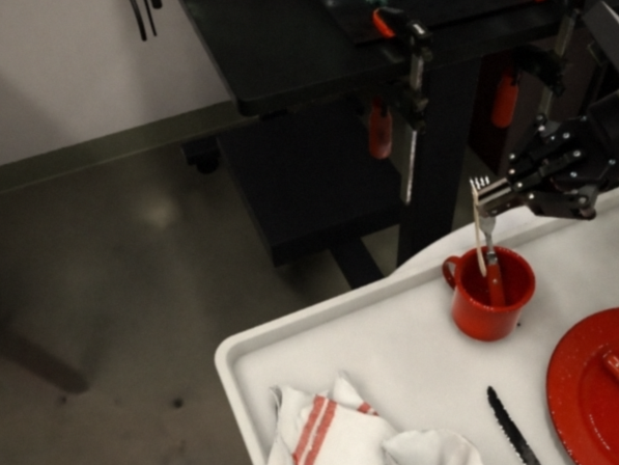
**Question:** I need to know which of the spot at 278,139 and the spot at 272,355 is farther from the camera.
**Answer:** spot at 278,139

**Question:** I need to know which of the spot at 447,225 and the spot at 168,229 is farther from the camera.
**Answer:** spot at 168,229

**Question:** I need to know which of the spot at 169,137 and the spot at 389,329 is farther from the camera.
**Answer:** spot at 169,137

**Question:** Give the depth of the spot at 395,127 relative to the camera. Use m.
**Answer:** 2.11

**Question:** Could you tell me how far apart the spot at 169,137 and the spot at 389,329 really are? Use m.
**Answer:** 1.53

